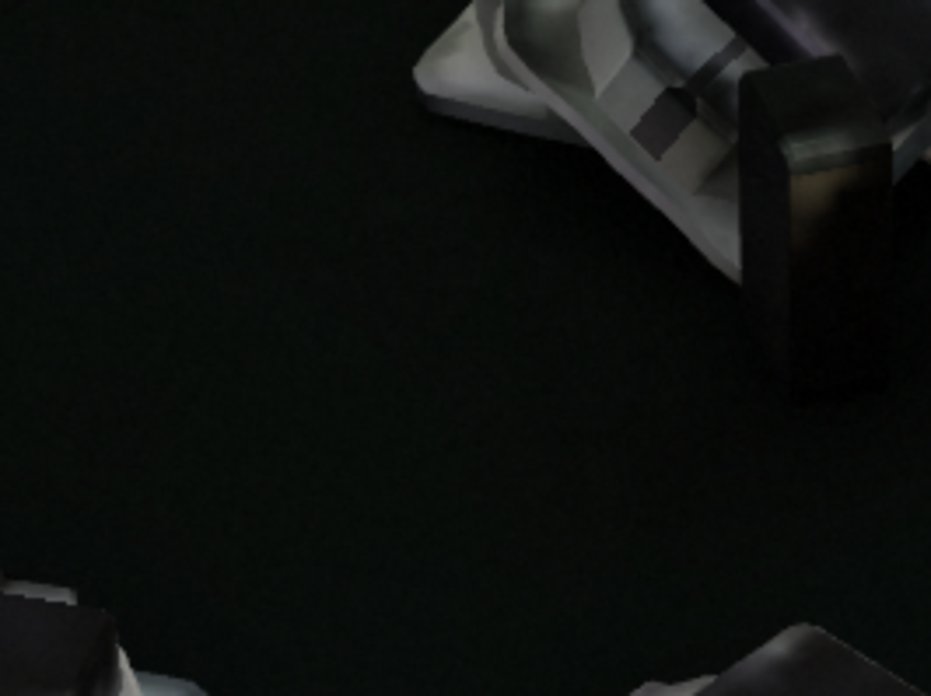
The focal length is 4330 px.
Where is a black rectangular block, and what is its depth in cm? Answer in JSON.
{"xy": [785, 253], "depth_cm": 48.5}
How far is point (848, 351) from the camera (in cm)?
49.5
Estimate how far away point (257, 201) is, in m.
0.530
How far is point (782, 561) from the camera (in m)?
0.478
